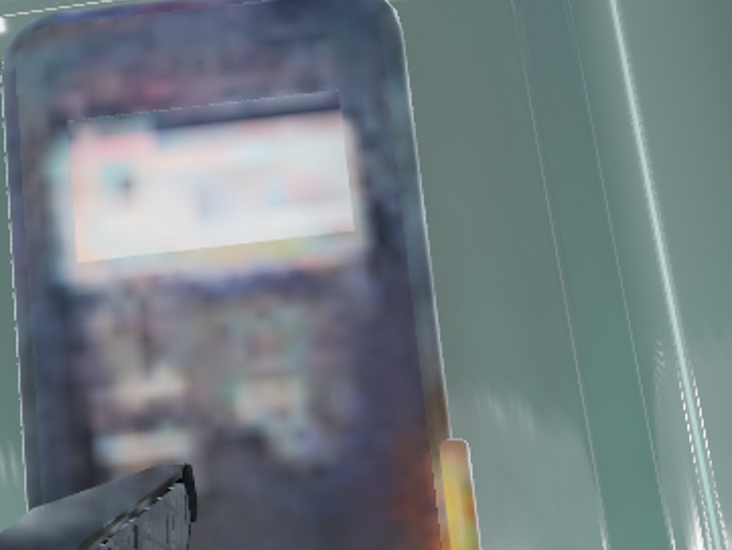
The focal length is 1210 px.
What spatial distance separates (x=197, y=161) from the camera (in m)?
0.133

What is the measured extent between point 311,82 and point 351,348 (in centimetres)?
3.0

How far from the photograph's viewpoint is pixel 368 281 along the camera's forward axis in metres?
0.130

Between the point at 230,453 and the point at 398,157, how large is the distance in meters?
0.037

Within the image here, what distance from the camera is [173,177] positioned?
0.133 metres

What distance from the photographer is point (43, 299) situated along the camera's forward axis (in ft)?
0.430

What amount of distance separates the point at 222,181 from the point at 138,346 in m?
0.020

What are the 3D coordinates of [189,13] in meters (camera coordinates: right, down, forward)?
(-0.020, -0.029, 0.136)

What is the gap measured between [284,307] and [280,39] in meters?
0.030

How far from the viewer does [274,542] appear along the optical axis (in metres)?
0.127

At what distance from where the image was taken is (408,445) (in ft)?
0.414

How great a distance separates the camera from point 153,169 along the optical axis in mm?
133

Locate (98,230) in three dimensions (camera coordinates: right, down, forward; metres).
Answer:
(-0.029, -0.005, 0.132)

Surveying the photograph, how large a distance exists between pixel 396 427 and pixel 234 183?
0.032 meters

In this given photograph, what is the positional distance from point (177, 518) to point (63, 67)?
0.190 feet

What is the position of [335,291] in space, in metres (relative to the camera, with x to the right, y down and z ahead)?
(-0.003, 0.002, 0.130)

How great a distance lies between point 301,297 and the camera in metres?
0.130

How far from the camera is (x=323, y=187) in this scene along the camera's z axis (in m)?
0.132
